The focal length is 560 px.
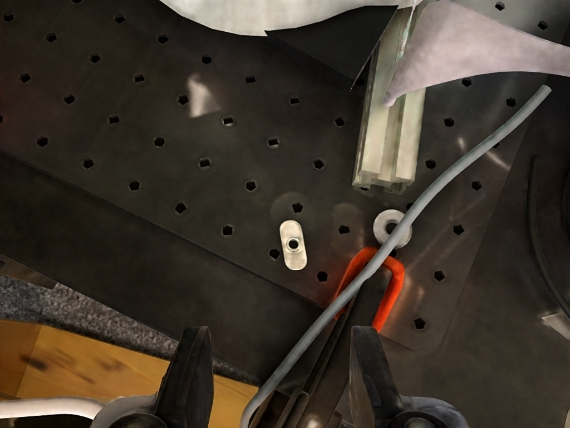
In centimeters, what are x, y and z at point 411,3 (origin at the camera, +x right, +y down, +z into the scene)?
(6.1, -10.1, 27.0)

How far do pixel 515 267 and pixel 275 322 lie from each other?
0.126 m

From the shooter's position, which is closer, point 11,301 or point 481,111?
point 481,111

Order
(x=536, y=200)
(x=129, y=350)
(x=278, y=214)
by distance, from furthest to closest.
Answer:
(x=129, y=350), (x=536, y=200), (x=278, y=214)

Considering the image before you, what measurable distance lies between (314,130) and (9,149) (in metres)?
0.151

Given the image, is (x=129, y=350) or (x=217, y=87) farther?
(x=129, y=350)

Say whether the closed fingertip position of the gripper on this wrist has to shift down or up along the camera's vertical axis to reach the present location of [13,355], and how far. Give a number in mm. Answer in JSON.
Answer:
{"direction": "down", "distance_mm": 182}

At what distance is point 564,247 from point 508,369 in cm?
7.0

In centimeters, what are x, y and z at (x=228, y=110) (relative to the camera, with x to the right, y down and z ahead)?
(-2.9, -5.2, 28.7)

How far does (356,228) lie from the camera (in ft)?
0.906

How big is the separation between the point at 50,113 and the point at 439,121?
0.197 meters

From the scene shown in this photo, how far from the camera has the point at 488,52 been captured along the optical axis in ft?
0.498

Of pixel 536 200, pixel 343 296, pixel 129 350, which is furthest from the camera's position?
pixel 129 350

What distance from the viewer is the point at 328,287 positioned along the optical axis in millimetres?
269

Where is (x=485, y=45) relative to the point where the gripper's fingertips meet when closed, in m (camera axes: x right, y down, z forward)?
(0.055, -0.082, 0.004)

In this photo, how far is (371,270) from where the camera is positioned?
25.3 cm

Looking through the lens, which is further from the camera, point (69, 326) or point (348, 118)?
point (69, 326)

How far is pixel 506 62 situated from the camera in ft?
0.501

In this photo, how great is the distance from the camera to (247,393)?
960 mm

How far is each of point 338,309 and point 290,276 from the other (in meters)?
0.030

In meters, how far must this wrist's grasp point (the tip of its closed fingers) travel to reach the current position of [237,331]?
0.130

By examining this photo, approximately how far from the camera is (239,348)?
27.2 cm

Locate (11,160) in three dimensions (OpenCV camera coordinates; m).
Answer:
(-0.139, -0.027, 0.287)

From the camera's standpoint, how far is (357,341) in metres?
0.134

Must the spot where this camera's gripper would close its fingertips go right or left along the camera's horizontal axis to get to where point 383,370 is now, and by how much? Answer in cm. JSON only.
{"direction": "right", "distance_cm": 2.2}

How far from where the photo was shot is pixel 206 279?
279 millimetres

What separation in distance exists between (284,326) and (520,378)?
118 millimetres
